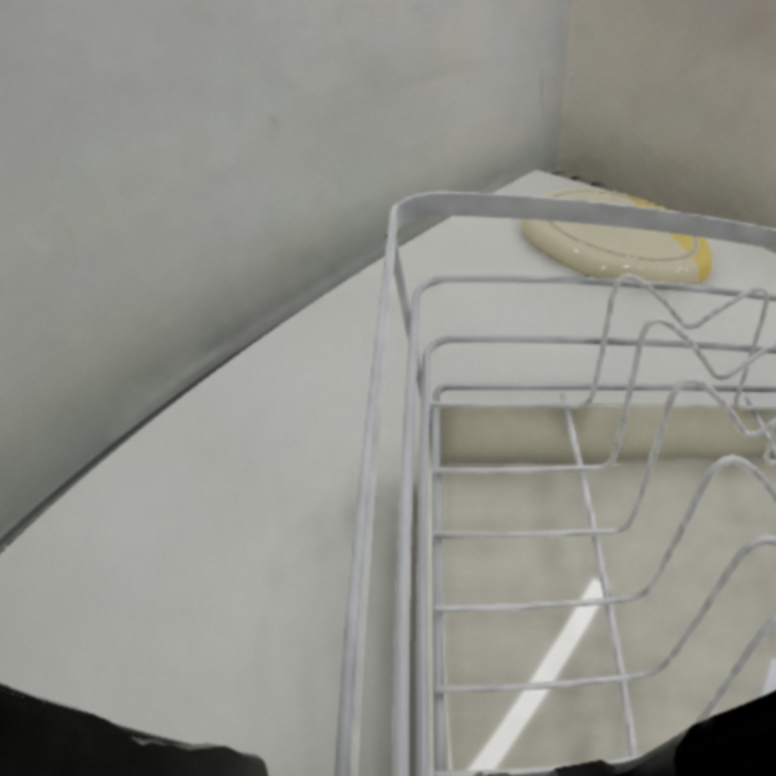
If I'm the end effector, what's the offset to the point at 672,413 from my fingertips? Right: 13.1 cm; up: 4.5 cm; forward: 19.3 cm
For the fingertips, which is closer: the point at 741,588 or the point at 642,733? The point at 642,733
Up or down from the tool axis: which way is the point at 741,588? Down
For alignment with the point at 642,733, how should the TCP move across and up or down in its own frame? Right: 9.2 cm; down: 8.2 cm
